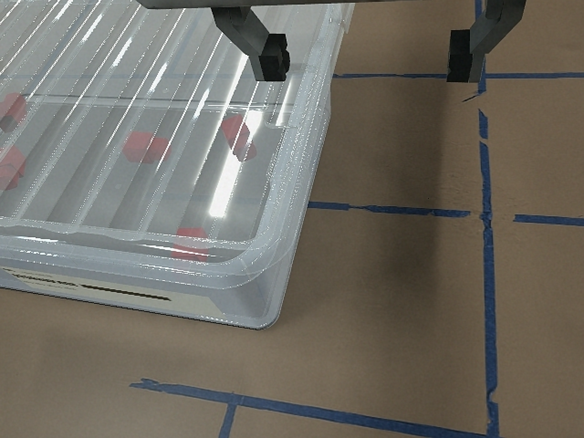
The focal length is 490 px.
* **camera-nearest of the point at (474, 133) and the point at (51, 380):** point at (51, 380)
* **the point at (474, 133) → the point at (514, 268) length (centimetres):** 20
* **the point at (555, 380) depth estimate (centimetres):** 45
* **the point at (555, 380) distance from the point at (51, 380) (centimetres):** 50
